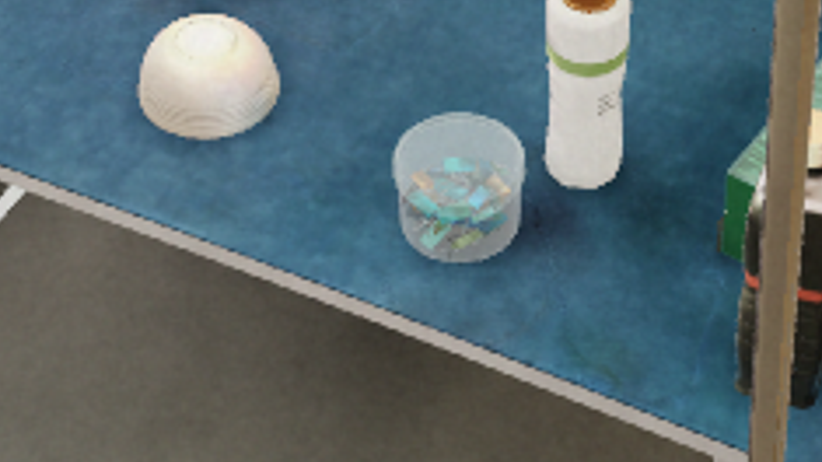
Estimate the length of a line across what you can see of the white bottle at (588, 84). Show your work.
Physical size ≈ 5.5 cm
Edge pixels: (550, 84), (621, 84)
Size in the image = 621 - 550 = 71 px
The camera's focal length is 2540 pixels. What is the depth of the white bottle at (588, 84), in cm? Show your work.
Depth = focal length · physical size / size in the image = 2540 · 5.5 / 71 = 196.8 cm
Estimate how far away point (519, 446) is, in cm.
275.3
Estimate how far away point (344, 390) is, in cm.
280.7
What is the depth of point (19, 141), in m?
2.07
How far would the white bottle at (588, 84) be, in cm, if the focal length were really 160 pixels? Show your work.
Depth = focal length · physical size / size in the image = 160 · 5.5 / 71 = 12.4 cm
